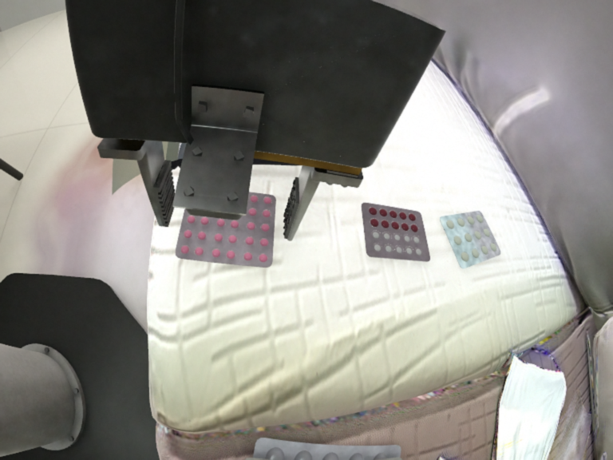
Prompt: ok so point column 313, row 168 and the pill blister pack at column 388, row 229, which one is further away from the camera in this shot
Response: pill blister pack at column 388, row 229

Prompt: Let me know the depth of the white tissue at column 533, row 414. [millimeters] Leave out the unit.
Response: 160

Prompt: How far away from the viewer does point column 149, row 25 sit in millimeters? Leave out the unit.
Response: 66

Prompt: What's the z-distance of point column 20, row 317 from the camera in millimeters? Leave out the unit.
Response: 343

